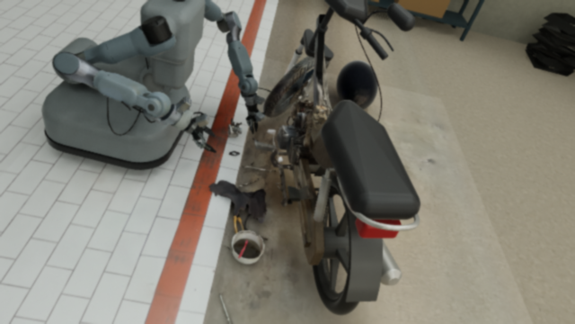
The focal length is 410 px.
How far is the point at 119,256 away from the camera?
165.8cm

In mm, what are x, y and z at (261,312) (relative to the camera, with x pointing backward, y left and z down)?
(-1660, 103, 608)

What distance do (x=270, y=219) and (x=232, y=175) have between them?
319 mm

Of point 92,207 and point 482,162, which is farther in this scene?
point 482,162

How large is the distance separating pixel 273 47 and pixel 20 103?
192.2cm

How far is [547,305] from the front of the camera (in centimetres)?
200.6

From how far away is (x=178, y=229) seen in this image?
5.970 feet

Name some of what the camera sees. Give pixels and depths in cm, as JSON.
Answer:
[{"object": "dark cloth rag", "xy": [233, 194], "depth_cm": 201.0}, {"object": "round drain pan", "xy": [255, 243], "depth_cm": 190.5}]

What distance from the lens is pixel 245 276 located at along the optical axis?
1.77m

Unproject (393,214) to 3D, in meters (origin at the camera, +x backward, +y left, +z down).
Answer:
(-1.177, -0.302, 0.151)

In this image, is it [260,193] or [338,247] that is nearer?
[338,247]

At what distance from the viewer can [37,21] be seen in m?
2.87

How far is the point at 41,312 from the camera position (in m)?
1.44

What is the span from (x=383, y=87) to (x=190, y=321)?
244.6cm

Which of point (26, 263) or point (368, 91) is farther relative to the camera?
point (368, 91)

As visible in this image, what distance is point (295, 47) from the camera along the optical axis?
3.55m

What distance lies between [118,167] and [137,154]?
197mm

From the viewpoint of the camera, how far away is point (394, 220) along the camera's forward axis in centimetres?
123.1
